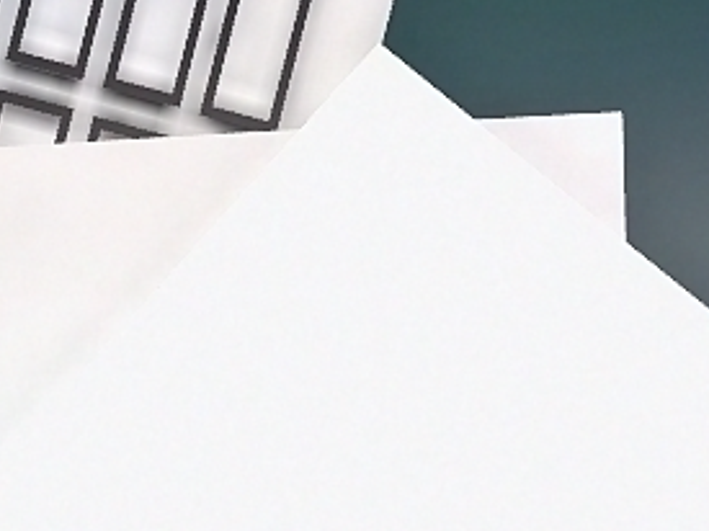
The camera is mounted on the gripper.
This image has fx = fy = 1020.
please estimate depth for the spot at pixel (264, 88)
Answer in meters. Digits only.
0.140
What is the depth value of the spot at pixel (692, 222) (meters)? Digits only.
0.155
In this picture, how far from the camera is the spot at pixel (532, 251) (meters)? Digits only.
0.145
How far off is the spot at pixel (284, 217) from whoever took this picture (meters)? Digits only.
0.138
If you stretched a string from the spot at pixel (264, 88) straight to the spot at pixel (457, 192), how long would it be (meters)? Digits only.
0.029
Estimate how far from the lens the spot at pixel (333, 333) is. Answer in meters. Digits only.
0.139
